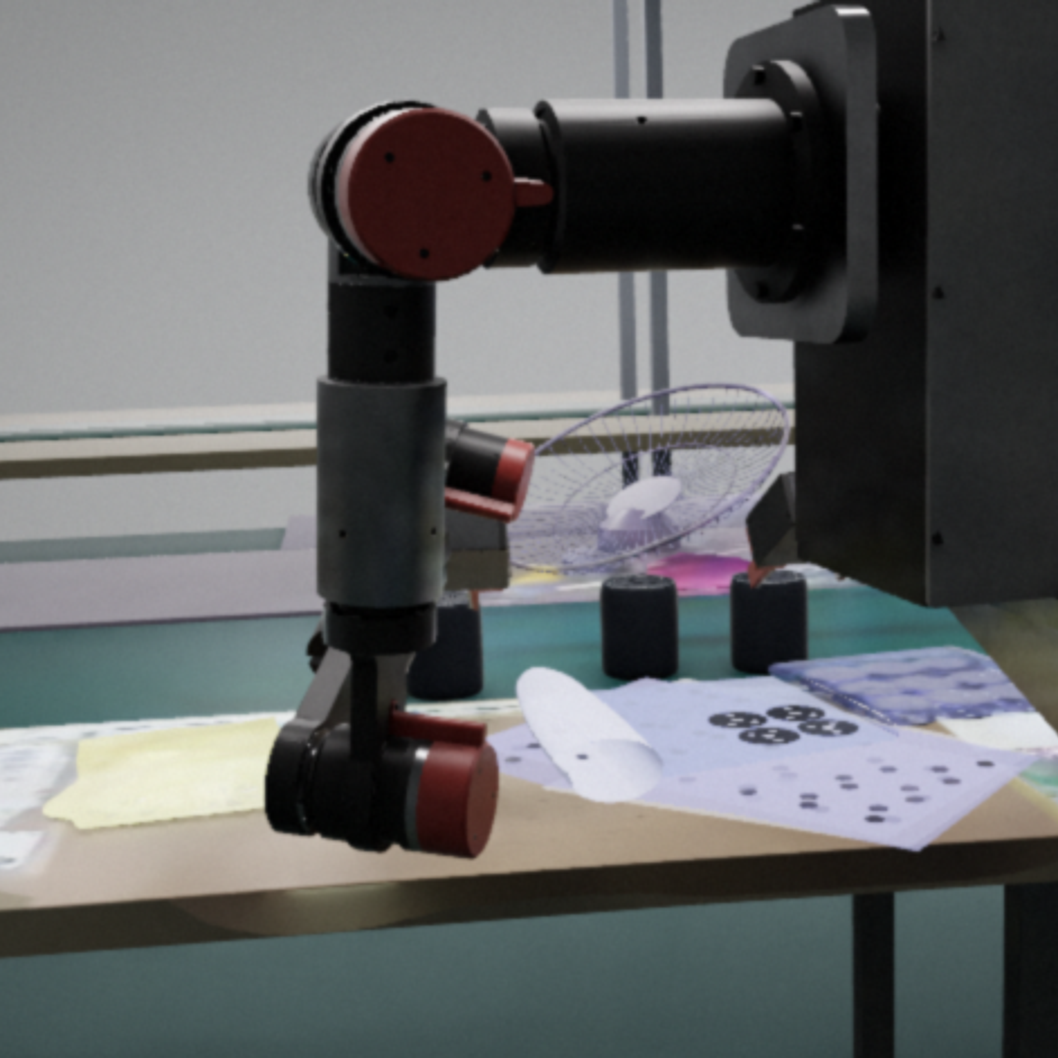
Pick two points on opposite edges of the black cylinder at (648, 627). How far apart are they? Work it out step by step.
Physical span ≈ 7.0 cm
Opposite edges: (599, 627), (678, 627)
Span in pixels = 678 − 599 = 79 px
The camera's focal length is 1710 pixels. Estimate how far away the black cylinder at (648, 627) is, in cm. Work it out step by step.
Depth = focal length × physical span ÷ span in pixels = 1710 × 7.0 ÷ 79 = 151.5 cm
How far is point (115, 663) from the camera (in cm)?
166.0
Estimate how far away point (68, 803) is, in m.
1.192
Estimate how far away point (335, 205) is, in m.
0.768
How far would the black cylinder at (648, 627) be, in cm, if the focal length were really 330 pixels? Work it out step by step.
Depth = focal length × physical span ÷ span in pixels = 330 × 7.0 ÷ 79 = 29.2 cm
